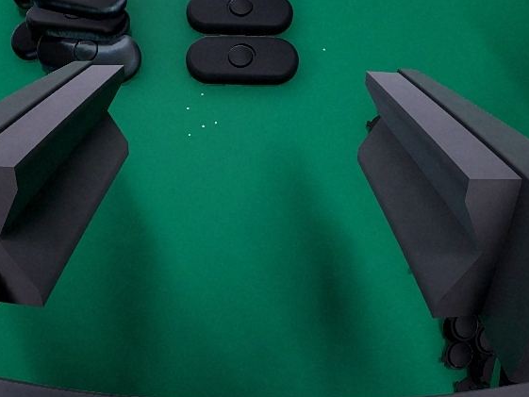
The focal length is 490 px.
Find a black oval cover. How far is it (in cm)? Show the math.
Position in the image: (213, 52)
Edges: (185, 60), (298, 60)
Span in pixels = 298 - 185 = 113 px
Physical span: about 4.5 cm
Distance = focal length * physical span / span in pixels = 490 * 4.5 / 113 = 19.5 cm
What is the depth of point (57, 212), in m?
0.073
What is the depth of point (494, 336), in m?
0.055
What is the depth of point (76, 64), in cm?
10.1
